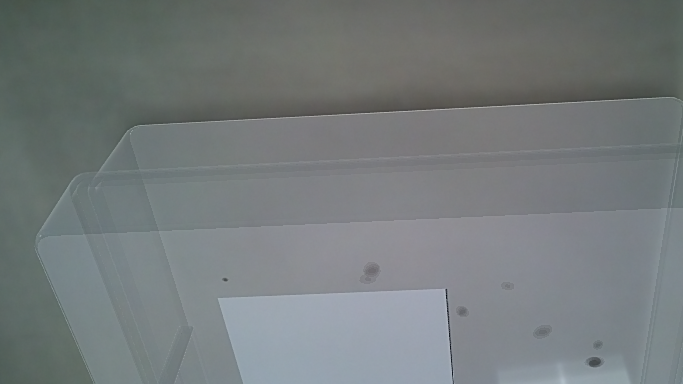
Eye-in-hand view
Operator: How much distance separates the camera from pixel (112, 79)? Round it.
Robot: Approx. 5 in.
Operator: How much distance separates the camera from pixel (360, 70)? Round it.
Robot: Approx. 4 in.
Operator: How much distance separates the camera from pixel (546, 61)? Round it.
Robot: Approx. 4 in.
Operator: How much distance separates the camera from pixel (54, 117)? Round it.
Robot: Approx. 5 in.
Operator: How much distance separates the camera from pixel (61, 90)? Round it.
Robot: Approx. 5 in.
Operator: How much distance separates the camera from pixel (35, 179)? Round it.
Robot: Approx. 5 in.
